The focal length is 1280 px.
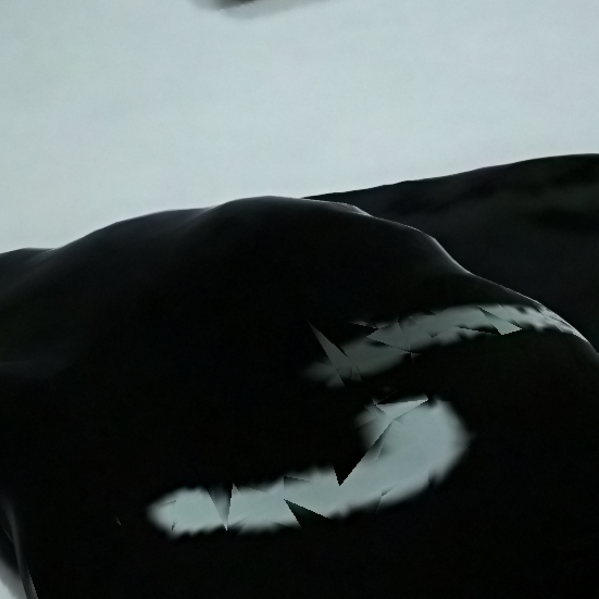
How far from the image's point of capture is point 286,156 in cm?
27.1

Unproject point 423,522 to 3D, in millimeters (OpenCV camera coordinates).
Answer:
(14, 25, 145)

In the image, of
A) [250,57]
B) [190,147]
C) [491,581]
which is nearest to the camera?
[491,581]

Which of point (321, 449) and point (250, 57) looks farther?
point (250, 57)

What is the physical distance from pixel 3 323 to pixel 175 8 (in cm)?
16.4

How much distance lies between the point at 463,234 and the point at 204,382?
7.9 centimetres

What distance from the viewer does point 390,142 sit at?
27.1cm

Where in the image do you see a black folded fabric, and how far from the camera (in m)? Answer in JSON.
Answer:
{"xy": [239, 562], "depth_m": 0.146}

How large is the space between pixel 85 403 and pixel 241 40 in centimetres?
17.0

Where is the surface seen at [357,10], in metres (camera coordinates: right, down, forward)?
(0.015, -0.073, 0.326)

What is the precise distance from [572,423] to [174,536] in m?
0.049

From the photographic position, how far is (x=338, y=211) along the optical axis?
185mm

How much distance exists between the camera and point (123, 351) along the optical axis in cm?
17.6

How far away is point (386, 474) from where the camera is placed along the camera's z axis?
0.487ft

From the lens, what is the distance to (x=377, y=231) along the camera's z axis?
0.588ft

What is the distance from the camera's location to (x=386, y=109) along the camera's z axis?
0.929 ft

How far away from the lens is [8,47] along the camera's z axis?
329 mm

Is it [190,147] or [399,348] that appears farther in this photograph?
[190,147]
